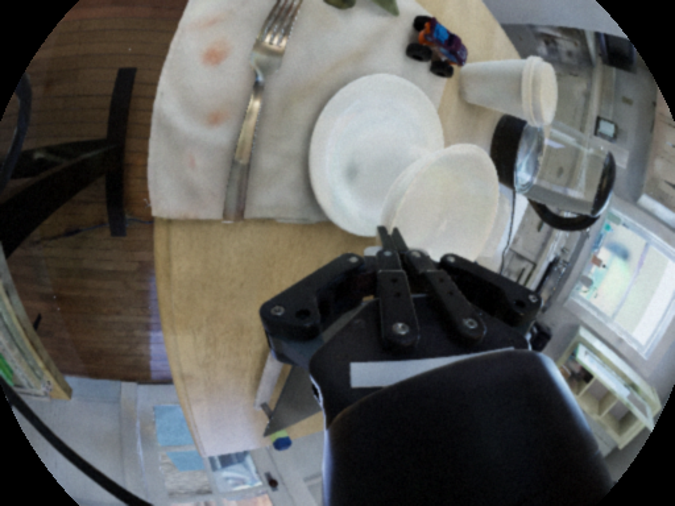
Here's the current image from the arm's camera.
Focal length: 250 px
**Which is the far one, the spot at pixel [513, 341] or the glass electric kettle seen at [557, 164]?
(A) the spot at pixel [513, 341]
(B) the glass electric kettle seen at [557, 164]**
B

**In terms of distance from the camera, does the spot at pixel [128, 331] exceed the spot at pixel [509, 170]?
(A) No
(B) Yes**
B

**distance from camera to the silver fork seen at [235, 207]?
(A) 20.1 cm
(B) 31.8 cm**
A

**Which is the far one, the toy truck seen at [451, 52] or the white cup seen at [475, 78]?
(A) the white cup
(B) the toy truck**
A

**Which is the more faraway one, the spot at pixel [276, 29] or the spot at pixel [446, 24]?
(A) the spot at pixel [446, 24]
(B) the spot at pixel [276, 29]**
A

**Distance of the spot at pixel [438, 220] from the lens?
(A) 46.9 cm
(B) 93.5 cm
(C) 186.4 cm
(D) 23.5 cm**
D

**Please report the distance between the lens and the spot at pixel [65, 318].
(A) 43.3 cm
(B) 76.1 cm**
B

